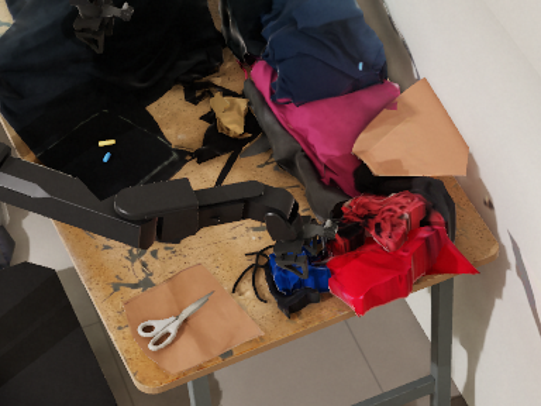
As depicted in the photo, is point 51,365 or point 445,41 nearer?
point 445,41

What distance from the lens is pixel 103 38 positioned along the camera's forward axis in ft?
13.77

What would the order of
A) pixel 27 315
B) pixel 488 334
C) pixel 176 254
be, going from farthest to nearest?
pixel 27 315 → pixel 488 334 → pixel 176 254

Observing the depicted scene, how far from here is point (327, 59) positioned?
408.8 cm

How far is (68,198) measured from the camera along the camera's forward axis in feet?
11.76

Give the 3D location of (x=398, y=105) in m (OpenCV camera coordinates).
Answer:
(0.291, -0.224, 4.023)

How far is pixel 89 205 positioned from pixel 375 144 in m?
0.73

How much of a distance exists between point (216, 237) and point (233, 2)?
25.16 inches

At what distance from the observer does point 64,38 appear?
437.6 centimetres

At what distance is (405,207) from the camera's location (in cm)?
381.5

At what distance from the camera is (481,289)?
4.18 meters

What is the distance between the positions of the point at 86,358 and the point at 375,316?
833 mm

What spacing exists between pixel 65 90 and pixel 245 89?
1.471 ft

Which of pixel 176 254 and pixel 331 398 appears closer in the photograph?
pixel 176 254

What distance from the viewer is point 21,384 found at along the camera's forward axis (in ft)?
14.46

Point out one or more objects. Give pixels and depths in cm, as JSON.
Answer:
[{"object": "folded pink fabric", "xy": [313, 121], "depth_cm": 405.4}, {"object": "navy blue fabric", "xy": [324, 47], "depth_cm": 410.4}, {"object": "beige fabric scrap", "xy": [230, 106], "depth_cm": 418.6}, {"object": "red fabric", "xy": [367, 291], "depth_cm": 375.6}, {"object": "folded grey fabric", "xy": [303, 167], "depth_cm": 403.0}]

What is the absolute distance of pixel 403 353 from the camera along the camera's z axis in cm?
471.3

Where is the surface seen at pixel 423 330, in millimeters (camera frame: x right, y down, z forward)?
(413, 345, 4761)
